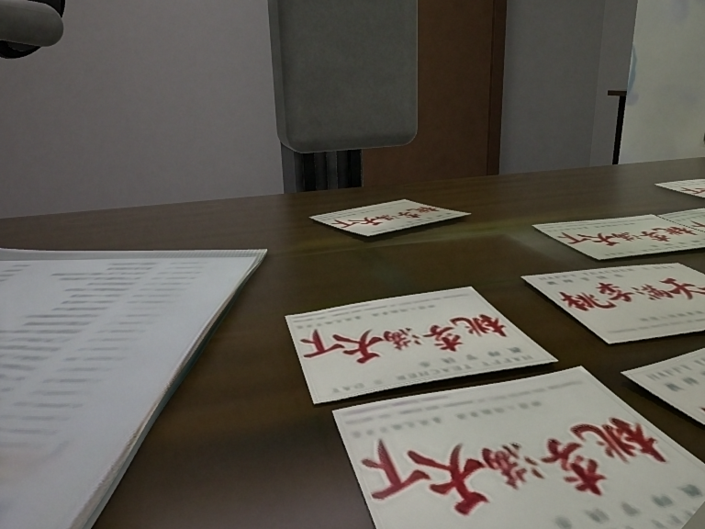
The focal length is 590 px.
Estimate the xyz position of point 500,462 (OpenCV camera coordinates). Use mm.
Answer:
(49, 66, 195)

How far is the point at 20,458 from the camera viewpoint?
0.200 meters

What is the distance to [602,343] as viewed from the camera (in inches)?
10.91

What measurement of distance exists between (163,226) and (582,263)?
0.343 metres

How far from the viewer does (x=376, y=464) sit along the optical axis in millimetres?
196

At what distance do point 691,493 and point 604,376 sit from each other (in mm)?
76

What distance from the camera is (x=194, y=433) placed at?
219mm

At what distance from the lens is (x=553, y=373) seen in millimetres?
245

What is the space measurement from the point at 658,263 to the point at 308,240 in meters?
0.246

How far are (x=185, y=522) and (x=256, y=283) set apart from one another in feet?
0.672

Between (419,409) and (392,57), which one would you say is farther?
(392,57)

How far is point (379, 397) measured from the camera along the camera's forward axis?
0.238 m

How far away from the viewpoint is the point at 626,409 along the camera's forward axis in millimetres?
219

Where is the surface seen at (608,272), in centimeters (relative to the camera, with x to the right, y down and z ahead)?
(15.6, 0.5, 35.8)

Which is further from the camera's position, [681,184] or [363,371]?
[681,184]

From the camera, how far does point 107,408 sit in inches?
9.07

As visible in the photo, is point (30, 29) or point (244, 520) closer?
point (244, 520)
